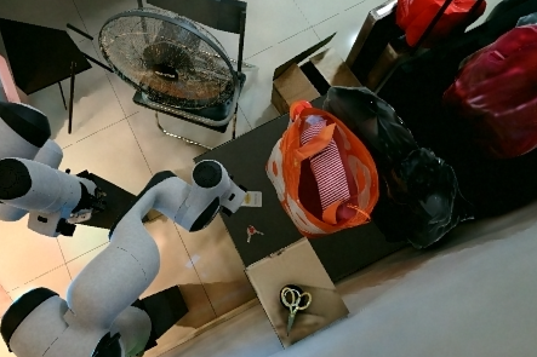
**What depth would a depth sensor at the camera report for the brown cardboard box at (293,271)? Answer in a sentence.**
The z-distance from the camera to the brown cardboard box at (293,271) is 819 mm.

**Would a 210 mm slot accommodate the brown cardboard box at (293,271) widthwise?**
Yes

**Which of the suitcase at (378,58) or the red plastic bag at (496,98) is the shorter distance from the camera? Answer in a sentence.**
From the camera's viewpoint, the closer of the suitcase at (378,58) and the red plastic bag at (496,98) is the red plastic bag.

